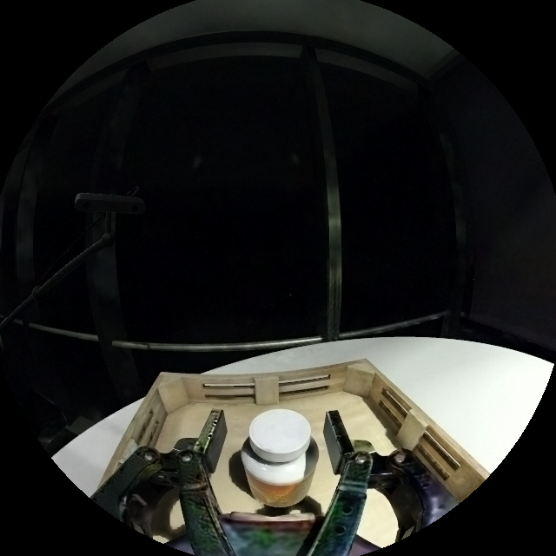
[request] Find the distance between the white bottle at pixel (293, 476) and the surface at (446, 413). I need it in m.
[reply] 0.247 m
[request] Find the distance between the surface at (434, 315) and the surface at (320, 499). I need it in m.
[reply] 1.118 m
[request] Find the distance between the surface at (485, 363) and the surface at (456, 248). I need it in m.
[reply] 0.907 m
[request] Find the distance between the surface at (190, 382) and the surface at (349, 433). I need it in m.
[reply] 0.211 m
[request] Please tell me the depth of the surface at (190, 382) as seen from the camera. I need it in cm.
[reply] 22.2 cm
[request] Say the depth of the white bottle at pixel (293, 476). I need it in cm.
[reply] 8.0 cm
